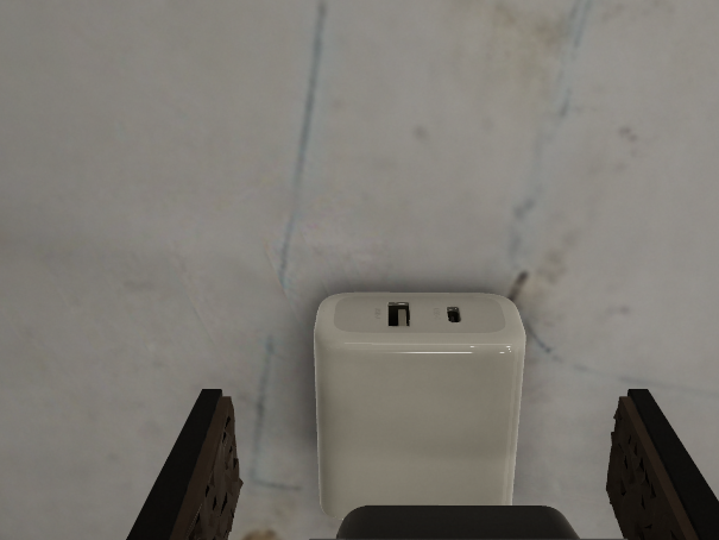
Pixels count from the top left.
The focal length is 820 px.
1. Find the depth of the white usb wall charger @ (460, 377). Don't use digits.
eighteen centimetres
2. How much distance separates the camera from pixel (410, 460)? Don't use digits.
nineteen centimetres
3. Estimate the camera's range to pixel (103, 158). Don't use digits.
nineteen centimetres
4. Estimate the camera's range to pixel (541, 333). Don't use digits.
twenty centimetres
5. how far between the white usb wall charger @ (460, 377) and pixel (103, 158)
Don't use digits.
nine centimetres
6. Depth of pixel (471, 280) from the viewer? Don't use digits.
twenty centimetres
